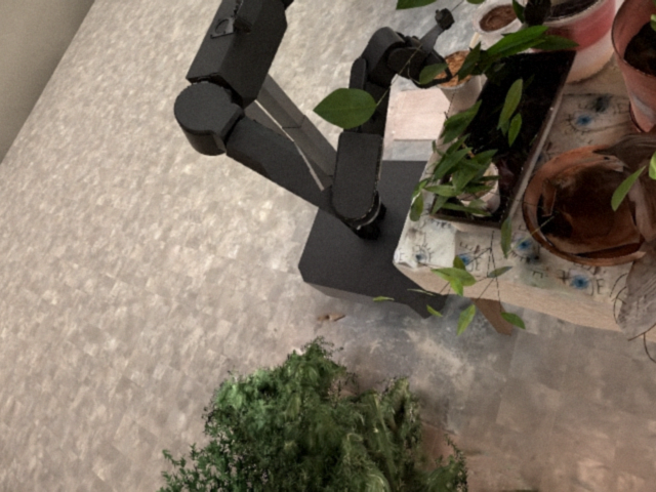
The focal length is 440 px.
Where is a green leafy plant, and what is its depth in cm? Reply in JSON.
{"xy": [353, 110], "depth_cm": 77.5}
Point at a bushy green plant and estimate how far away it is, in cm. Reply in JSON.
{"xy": [287, 454], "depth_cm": 113.4}
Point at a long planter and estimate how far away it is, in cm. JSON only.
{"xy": [535, 99], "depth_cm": 93.8}
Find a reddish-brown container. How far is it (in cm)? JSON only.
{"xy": [616, 235], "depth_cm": 76.0}
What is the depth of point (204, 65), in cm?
93.4
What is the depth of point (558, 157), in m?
0.87
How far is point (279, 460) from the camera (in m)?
1.15
